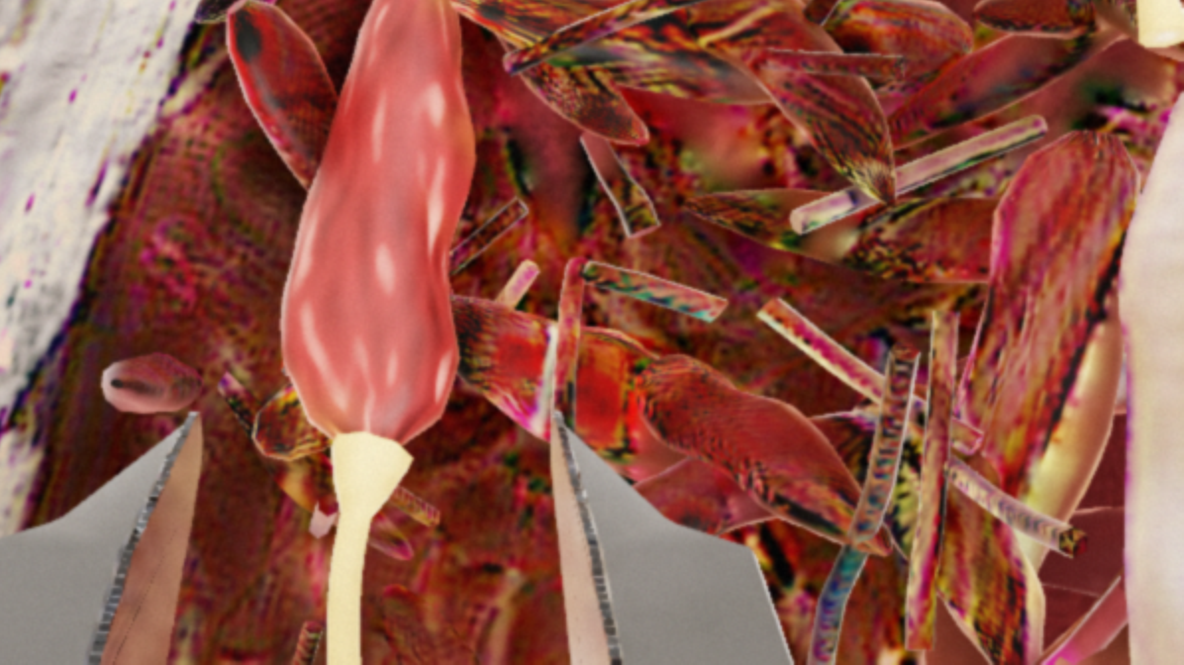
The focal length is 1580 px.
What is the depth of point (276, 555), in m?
0.243
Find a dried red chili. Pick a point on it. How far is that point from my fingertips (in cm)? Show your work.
Where the fingertips would meet: pixel (376, 435), depth ≈ 14.9 cm
Dried red chili: pixel (367, 347), depth ≈ 20.0 cm
Ahead = object depth − fingertip depth = 20.0 − 14.9 = 5.1 cm
Right of the fingertips ≈ -0.3 cm
Down from the fingertips ≈ -0.5 cm
Total distance = √(ahead² + right² + down²) = √(5.1² + (-0.3)² + (-0.5)²) = 5.1 cm
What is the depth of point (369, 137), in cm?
21.6
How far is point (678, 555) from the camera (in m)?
0.112
